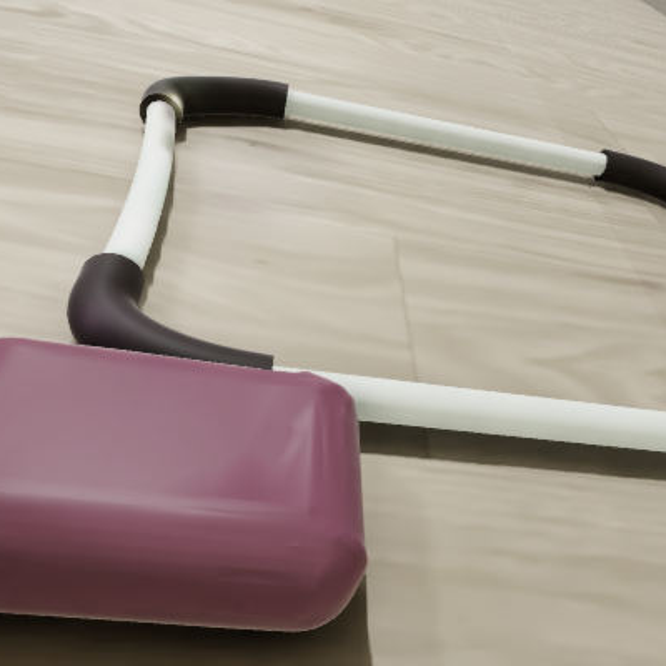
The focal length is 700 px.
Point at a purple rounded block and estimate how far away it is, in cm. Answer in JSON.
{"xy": [9, 472], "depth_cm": 15.3}
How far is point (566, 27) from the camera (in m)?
0.949
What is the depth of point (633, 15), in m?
1.187
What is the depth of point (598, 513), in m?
0.236
